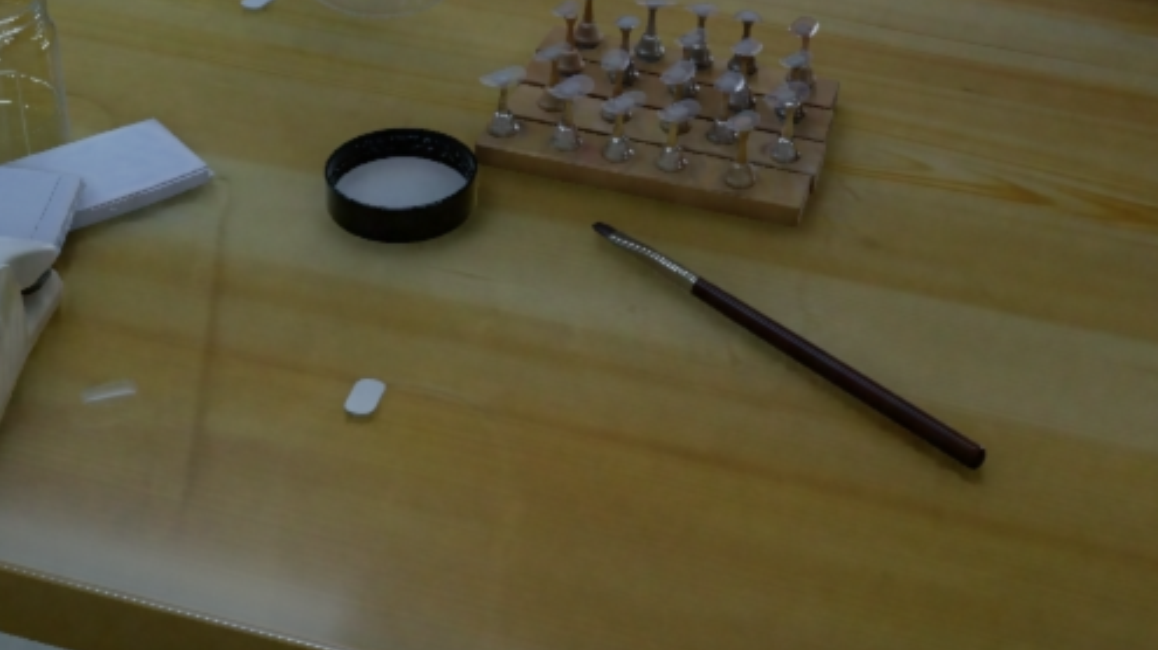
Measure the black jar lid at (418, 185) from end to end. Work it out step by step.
Physical span ≈ 4.7 cm
Endpoints: (325, 185), (476, 185)
Apparent span = 476 - 325 = 151 px
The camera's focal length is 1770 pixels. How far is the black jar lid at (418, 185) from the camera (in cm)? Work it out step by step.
Distance = focal length × physical span / apparent span = 1770 × 4.7 / 151 = 55.1 cm
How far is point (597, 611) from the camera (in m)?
0.436
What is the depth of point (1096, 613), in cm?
44.9
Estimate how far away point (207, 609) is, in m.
0.427
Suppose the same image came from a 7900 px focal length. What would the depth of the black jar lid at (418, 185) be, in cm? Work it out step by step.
Distance = focal length × physical span / apparent span = 7900 × 4.7 / 151 = 245.9 cm
